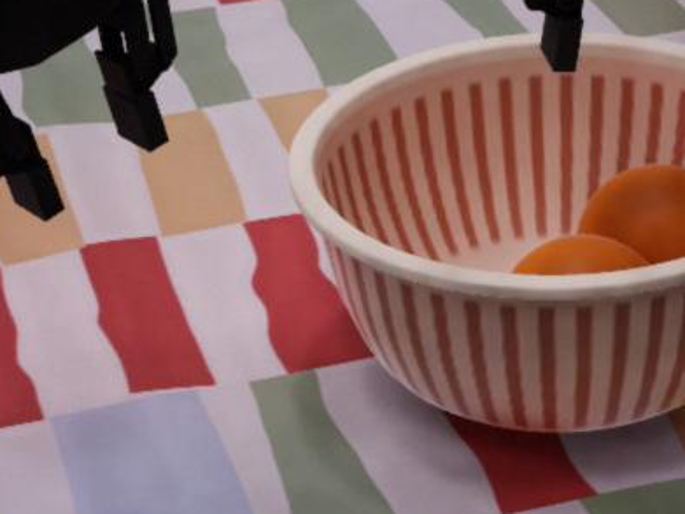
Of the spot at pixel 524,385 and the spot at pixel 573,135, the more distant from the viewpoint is the spot at pixel 573,135.
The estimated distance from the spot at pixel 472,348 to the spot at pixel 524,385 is 2.3 centimetres.
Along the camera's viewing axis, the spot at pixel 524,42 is 90.5 centimetres out.
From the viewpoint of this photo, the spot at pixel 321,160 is 84.8 centimetres away.
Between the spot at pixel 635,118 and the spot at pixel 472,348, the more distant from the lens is the spot at pixel 635,118.
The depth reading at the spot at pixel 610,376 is 78.1 centimetres.
